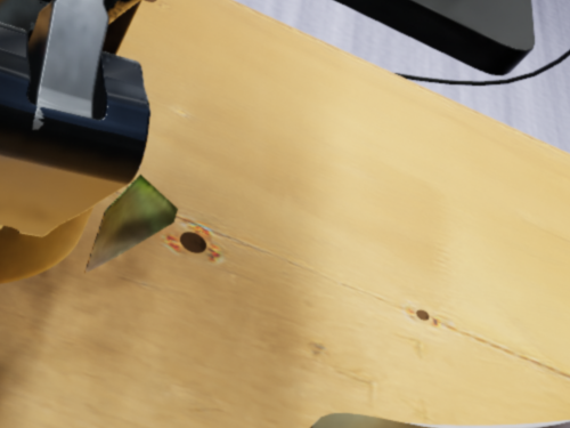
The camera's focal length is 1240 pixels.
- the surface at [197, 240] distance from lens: 37.8cm
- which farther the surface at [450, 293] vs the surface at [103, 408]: the surface at [450, 293]
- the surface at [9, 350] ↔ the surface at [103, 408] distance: 2.7cm
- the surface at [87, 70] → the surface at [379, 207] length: 24.6cm
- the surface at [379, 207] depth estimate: 43.3cm
